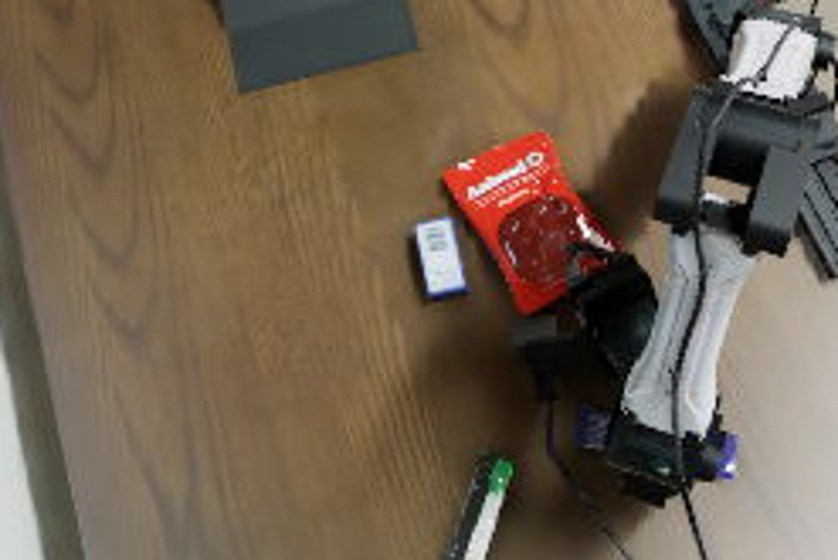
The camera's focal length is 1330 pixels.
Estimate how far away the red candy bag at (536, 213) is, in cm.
127.7
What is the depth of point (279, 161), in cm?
139.1
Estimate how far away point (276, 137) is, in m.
1.41
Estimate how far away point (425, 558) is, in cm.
118.8
